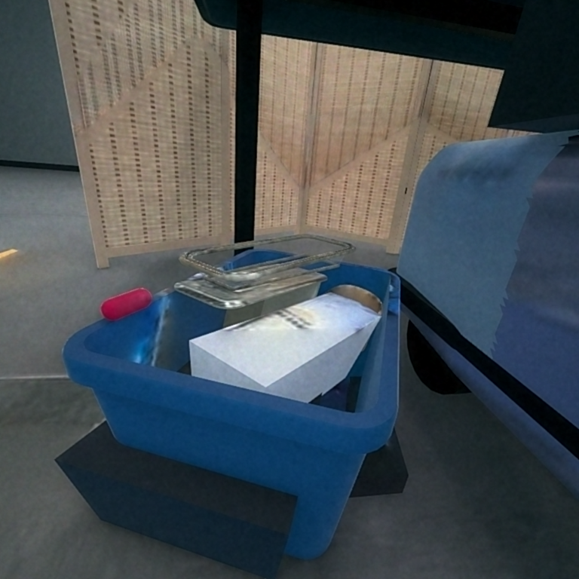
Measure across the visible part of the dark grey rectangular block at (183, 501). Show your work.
Physical span ≈ 20.0 cm
Edge pixels: (61, 453), (286, 542)
Span in pixels = √((286 − 61)² + (542 − 453)²) = 242 px
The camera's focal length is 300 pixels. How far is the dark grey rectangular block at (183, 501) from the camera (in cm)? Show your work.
Depth = focal length × physical span / span in pixels = 300 × 20.0 / 242 = 24.8 cm
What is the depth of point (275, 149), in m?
1.30
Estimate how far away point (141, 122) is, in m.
0.88
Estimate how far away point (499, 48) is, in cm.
86.4
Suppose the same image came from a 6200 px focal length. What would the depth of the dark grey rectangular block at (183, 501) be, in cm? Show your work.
Depth = focal length × physical span / span in pixels = 6200 × 20.0 / 242 = 512.4 cm
